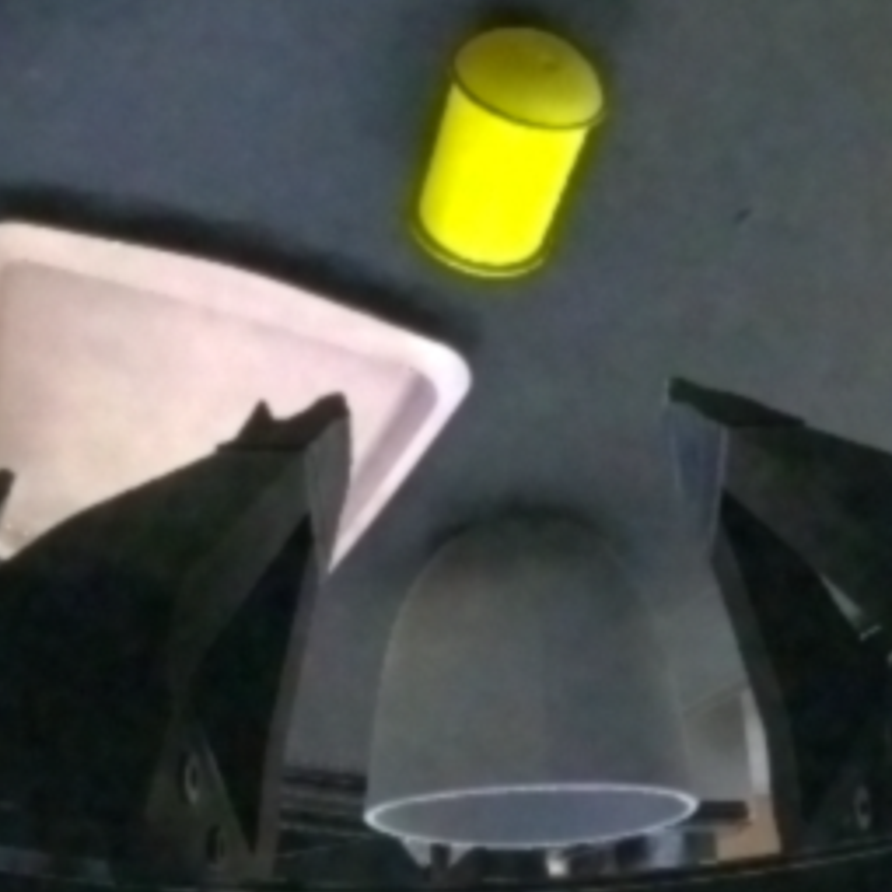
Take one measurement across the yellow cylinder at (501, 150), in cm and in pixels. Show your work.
Physical size ≈ 2.8 cm
Opposite edges: (441, 126), (566, 176)
Size in pixels = sqrt((566 - 441)^2 + (176 - 126)^2) = 135 px
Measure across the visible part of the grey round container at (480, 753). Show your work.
Physical size ≈ 10.6 cm
Opposite edges: (381, 682), (674, 682)
Size in pixels = 674 - 381 = 293 px
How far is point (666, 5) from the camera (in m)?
0.184
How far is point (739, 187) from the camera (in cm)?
22.4
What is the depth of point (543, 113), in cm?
17.1
